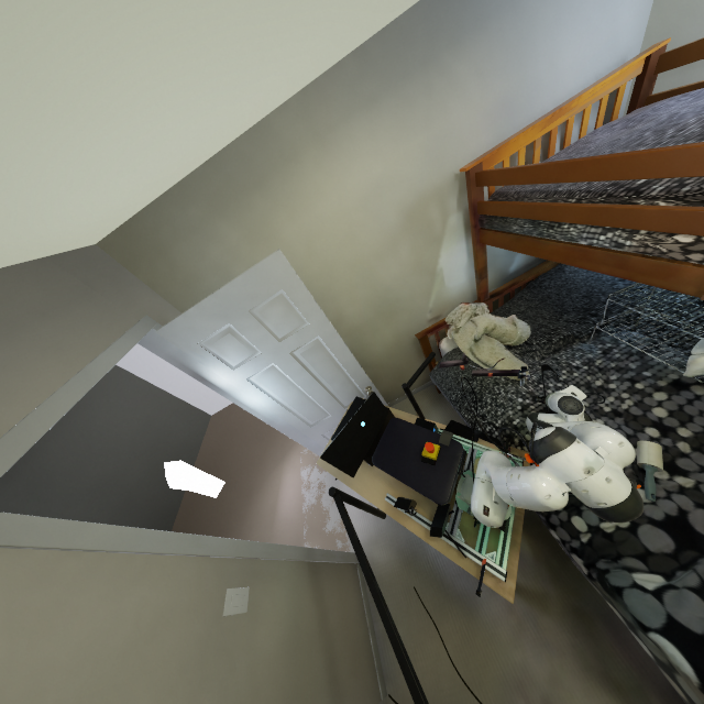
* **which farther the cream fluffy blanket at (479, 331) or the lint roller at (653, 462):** the cream fluffy blanket
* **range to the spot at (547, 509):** 0.5m
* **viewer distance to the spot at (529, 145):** 1.3m
